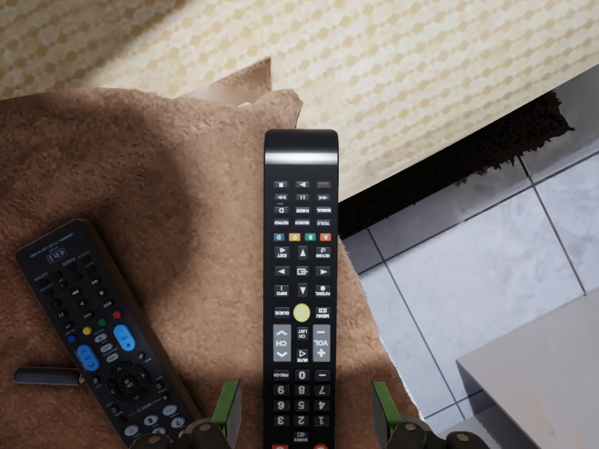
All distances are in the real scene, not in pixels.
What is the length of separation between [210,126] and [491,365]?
978 mm

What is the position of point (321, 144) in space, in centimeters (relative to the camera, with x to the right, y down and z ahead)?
(1.3, -4.9, 22.2)

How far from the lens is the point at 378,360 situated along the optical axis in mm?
248

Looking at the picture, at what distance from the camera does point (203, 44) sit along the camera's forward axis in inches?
12.07

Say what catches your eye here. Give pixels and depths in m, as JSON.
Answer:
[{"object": "black tv remote", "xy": [307, 238], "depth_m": 0.221}, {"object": "remote control", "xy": [88, 303], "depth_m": 0.228}]

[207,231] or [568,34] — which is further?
[568,34]

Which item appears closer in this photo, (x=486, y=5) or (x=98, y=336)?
(x=98, y=336)

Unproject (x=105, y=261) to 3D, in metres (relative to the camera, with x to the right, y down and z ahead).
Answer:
(-0.124, 0.023, 0.232)

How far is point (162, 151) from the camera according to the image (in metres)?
0.24

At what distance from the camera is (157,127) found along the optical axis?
0.787ft

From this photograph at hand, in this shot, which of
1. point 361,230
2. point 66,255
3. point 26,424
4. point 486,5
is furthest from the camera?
point 361,230

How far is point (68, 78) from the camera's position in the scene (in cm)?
30.7

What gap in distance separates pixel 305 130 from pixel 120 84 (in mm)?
186

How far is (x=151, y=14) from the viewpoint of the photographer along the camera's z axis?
305 millimetres

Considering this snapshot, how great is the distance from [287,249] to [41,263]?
0.510ft

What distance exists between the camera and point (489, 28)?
0.31m

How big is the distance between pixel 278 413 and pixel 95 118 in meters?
0.23

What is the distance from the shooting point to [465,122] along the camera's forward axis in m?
0.34
